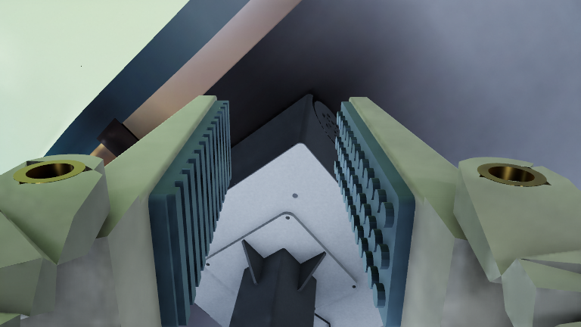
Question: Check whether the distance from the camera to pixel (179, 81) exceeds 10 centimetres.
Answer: Yes.

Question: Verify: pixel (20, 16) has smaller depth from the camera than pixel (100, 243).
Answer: No.

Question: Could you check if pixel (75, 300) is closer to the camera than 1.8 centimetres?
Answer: No.

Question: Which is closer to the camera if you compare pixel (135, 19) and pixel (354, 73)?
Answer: Pretty sure it's pixel (135, 19).

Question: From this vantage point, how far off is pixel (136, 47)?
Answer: That's 25.7 centimetres.

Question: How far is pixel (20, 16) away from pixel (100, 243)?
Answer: Close to 27.5 centimetres.

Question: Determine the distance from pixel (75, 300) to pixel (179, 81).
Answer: About 24.1 centimetres.

